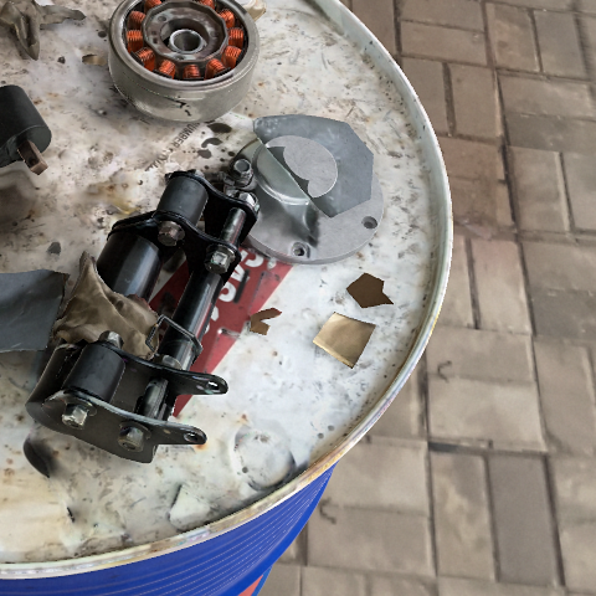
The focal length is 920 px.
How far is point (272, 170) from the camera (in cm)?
68.0
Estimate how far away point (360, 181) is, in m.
0.685
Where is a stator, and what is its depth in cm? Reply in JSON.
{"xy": [209, 77], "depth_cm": 69.1}
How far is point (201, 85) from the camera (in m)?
0.672
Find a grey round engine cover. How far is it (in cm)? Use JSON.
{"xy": [255, 167], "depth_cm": 68.2}
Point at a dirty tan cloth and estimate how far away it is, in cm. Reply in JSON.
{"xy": [90, 302], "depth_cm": 56.8}
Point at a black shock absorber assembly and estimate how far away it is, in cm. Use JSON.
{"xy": [145, 385], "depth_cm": 54.8}
